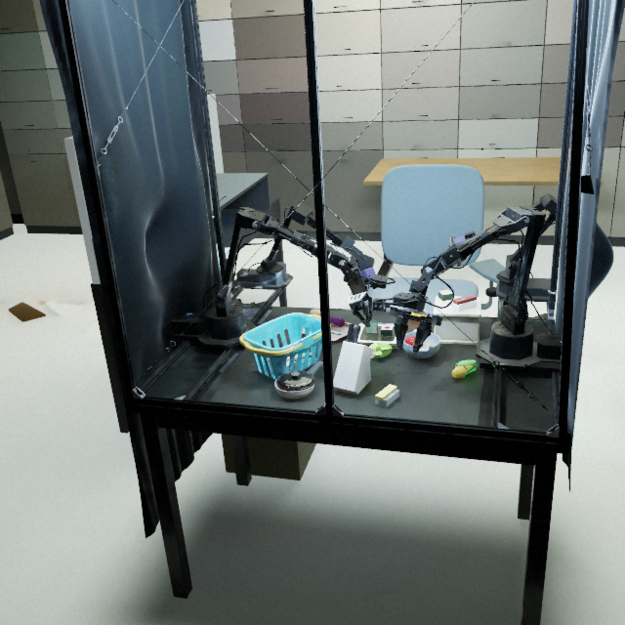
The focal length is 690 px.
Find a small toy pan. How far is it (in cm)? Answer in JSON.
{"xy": [304, 380], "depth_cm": 199.1}
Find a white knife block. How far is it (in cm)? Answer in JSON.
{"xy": [355, 375], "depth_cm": 196.1}
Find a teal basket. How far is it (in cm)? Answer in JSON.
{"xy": [297, 345], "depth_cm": 202.2}
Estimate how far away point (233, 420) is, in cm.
193.5
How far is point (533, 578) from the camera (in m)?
1.907
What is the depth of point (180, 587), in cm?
229.2
